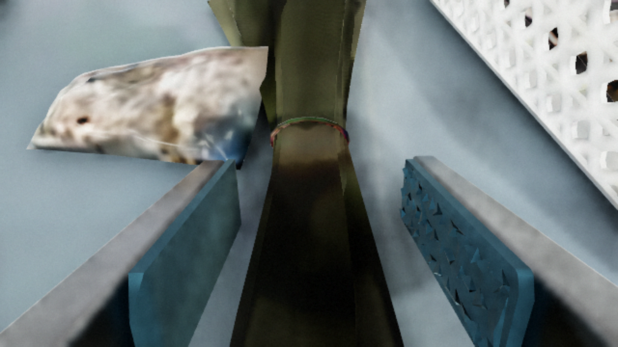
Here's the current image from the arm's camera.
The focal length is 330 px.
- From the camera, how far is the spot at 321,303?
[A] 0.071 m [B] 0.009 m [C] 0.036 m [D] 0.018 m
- A
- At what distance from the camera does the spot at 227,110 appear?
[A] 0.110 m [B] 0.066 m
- A
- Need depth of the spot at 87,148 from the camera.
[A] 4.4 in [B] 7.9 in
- A
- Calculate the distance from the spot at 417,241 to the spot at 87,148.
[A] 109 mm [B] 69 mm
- A
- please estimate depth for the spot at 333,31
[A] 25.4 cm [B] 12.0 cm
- B
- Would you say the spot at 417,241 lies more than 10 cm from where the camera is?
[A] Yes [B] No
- B
